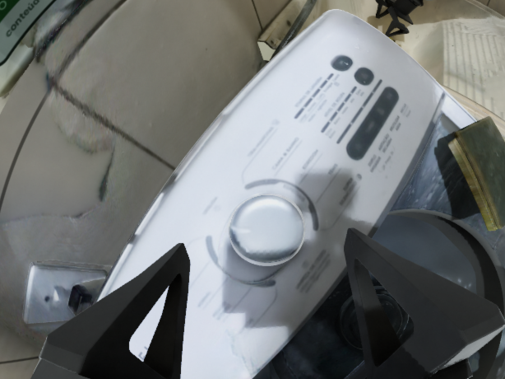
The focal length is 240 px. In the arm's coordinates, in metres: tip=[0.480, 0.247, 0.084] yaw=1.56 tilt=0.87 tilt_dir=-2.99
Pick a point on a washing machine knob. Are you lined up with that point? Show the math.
Washing machine knob: at (263, 239)
Going straight down, the gripper lands at: (282, 252)
Gap right in the picture ≈ -0.011 m
Gap up in the picture ≈ 0.009 m
Picture right, in the arm's axes = (cos(yaw), sin(yaw)) = (cos(1.56), sin(1.56)) = (0.011, 1.000)
Picture up, in the arm's axes = (-sin(yaw), cos(yaw)) = (-1.000, 0.011)
Move = gap right × picture right + gap up × picture up = -0.011 × (0.011, 1.000) + 0.009 × (-1.000, 0.011) = (-0.009, -0.011) m
Target = tip + move = (0.480, 0.247) + (-0.009, -0.011) = (0.471, 0.236) m
Length of the move = √((-0.009)² + (-0.011)²) = 0.014 m
Lined up (within 0.02 m)? 0.014 < 0.02, so yes
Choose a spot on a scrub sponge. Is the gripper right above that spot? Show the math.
Scrub sponge: at (502, 176)
Going straight down, the gripper lands at: (282, 252)
Gap right in the picture ≈ 0.243 m
Gap up in the picture ≈ 0.050 m
Picture right, in the arm's axes = (cos(yaw), sin(yaw)) = (cos(1.56), sin(1.56)) = (0.011, 1.000)
Picture up, in the arm's axes = (-sin(yaw), cos(yaw)) = (-1.000, 0.011)
Move = gap right × picture right + gap up × picture up = 0.243 × (0.011, 1.000) + 0.050 × (-1.000, 0.011) = (-0.047, 0.244) m
Target = tip + move = (0.480, 0.247) + (-0.047, 0.244) = (0.433, 0.491) m
Length of the move = √((-0.047)² + 0.244²) = 0.248 m
Lined up (within 0.02 m)? 0.248 ≥ 0.02, so no
